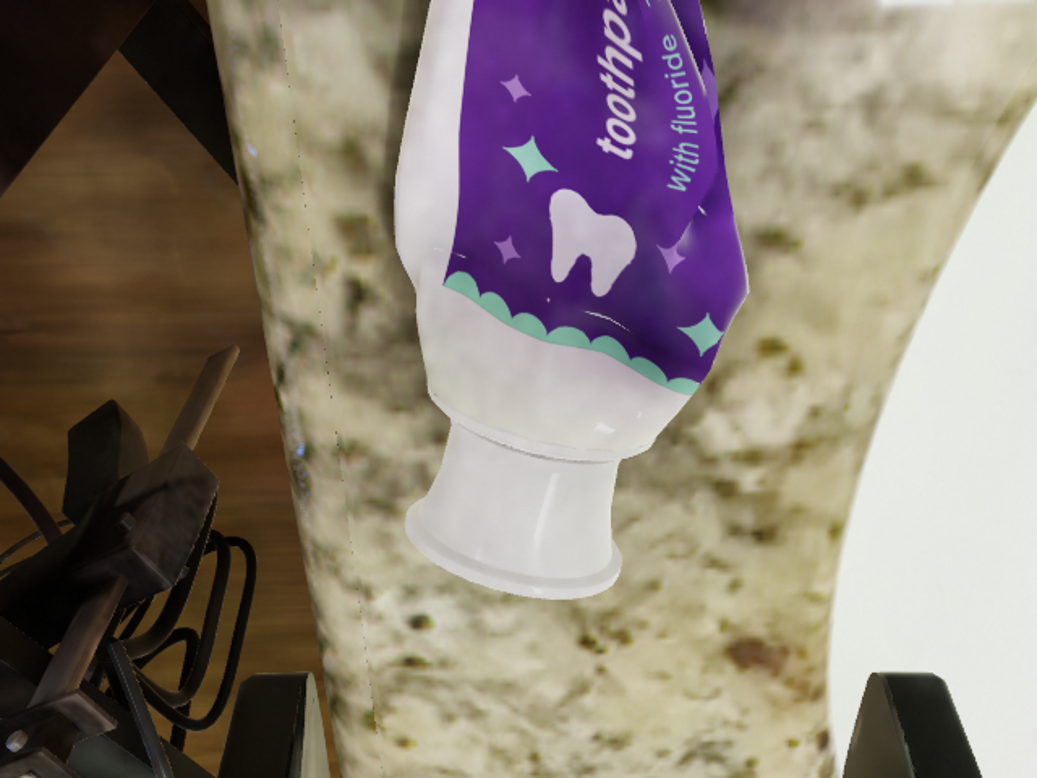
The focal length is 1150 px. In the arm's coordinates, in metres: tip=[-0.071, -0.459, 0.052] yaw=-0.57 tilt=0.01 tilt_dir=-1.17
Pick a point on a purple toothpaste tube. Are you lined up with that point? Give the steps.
Purple toothpaste tube: at (624, 243)
Where the gripper would land: (575, 489)
Error right in the image ≈ 0.006 m
Error up in the image ≈ 0.032 m
Image right, in the arm's axes = (cos(yaw), sin(yaw)) = (cos(-0.57), sin(-0.57)) = (0.842, -0.540)
Image up, in the arm's axes = (-sin(yaw), cos(yaw)) = (0.540, 0.842)
Move = error right * image right + error up * image up = 0.006 * (0.842, -0.540) + 0.032 * (0.540, 0.842) = (0.022, 0.024) m
Target = tip + move = (-0.071, -0.459) + (0.022, 0.024) = (-0.049, -0.435) m
Length of the move = sqrt(0.022^2 + 0.024^2) = 0.033 m
Lined up (within 0.02 m)? 0.033 >= 0.02, so no
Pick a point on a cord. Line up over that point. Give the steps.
Cord: at (157, 765)
Where the gripper would land: (575, 489)
Error right in the image ≈ -0.138 m
Error up in the image ≈ -0.256 m
Image right, in the arm's axes = (cos(yaw), sin(yaw)) = (cos(-0.57), sin(-0.57)) = (0.842, -0.540)
Image up, in the arm's axes = (-sin(yaw), cos(yaw)) = (0.540, 0.842)
Move = error right * image right + error up * image up = -0.138 * (0.842, -0.540) + (-0.256) * (0.540, 0.842) = (-0.254, -0.141) m
Target = tip + move = (-0.071, -0.459) + (-0.254, -0.141) = (-0.325, -0.600) m
Length of the move = sqrt((-0.254)^2 + (-0.141)^2) = 0.291 m
Lined up to begin with (within 0.02 m)? 0.291 >= 0.02, so no
